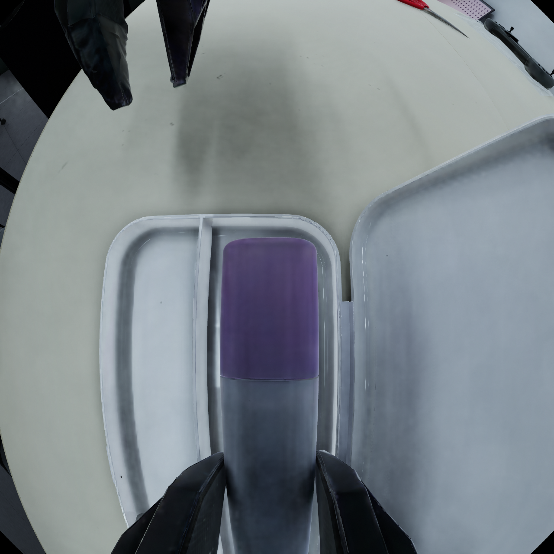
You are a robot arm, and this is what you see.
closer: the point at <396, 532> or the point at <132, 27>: The point at <396, 532>.
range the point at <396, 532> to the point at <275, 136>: 153 millimetres.
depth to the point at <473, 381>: 48 millimetres.
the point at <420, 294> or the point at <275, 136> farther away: The point at <275, 136>.
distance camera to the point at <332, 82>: 133 millimetres.
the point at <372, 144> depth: 123 millimetres.
